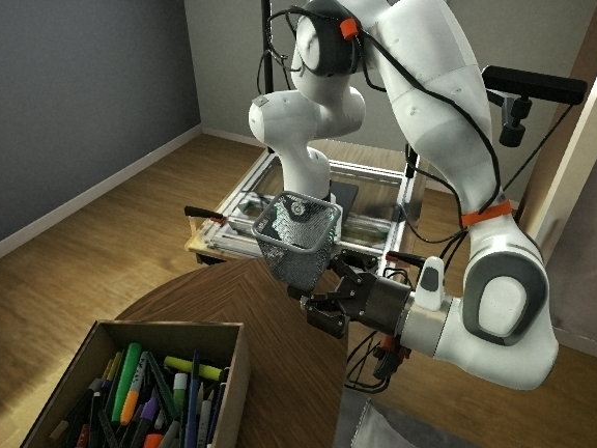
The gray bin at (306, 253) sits 52.3 centimeters from the camera.
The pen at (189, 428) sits 48.9 centimeters from the camera.
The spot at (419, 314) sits 54.2 centimeters from the camera.
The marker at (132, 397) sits 51.9 centimeters from the camera.
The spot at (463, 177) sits 57.6 centimeters from the camera.
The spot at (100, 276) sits 224.9 centimeters from the camera.
